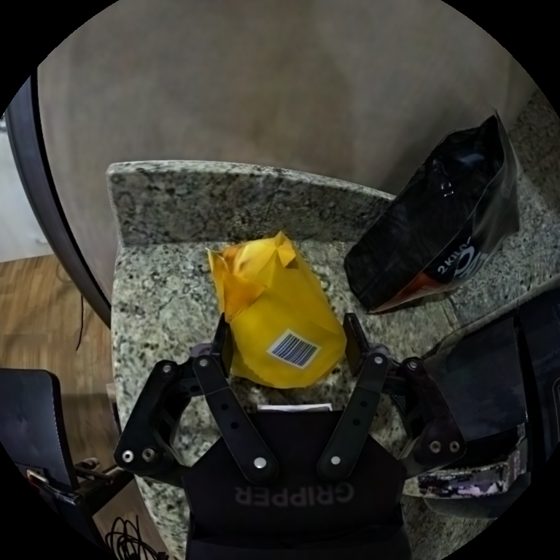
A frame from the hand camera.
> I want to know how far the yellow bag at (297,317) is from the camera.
0.111 meters
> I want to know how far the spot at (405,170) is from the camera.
0.277 meters
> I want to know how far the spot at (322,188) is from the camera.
0.249 meters
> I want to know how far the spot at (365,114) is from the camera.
0.186 meters
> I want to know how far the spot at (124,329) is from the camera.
0.177 meters
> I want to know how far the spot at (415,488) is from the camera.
0.102 meters
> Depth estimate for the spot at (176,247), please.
0.250 meters
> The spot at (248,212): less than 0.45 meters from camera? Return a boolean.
true
